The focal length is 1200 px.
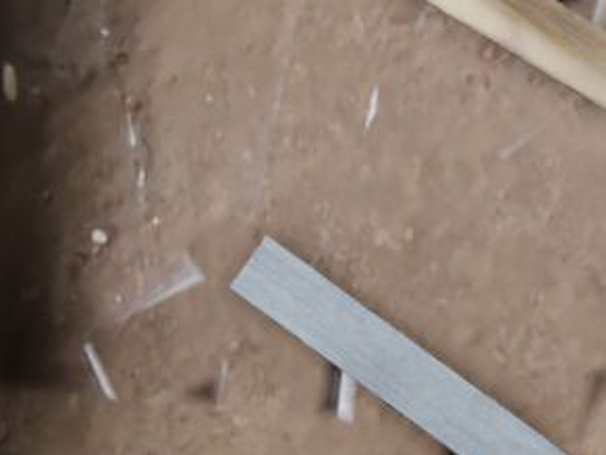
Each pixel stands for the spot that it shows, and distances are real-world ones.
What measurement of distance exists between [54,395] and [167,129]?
0.350ft

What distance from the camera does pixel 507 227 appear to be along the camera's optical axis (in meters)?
0.438

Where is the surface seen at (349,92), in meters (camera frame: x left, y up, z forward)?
(-0.017, 0.049, 0.435)

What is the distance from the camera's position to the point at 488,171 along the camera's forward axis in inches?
17.20

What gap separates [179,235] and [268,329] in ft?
0.155

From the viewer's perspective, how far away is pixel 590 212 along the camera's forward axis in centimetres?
43.8

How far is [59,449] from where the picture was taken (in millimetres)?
444

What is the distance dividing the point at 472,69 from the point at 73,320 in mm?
172

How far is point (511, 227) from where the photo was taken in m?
0.438

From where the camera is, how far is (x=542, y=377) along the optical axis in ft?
1.449

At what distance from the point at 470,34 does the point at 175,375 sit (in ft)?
0.537

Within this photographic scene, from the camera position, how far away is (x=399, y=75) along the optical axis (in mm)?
435

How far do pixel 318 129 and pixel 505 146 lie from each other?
0.067 metres

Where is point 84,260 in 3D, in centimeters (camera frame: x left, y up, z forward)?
(8.1, -1.2, 43.9)

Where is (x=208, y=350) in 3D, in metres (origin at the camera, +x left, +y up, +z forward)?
(0.035, -0.045, 0.442)

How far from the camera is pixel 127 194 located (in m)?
0.438

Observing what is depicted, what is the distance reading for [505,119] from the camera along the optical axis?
436mm

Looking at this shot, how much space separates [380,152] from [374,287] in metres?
0.049
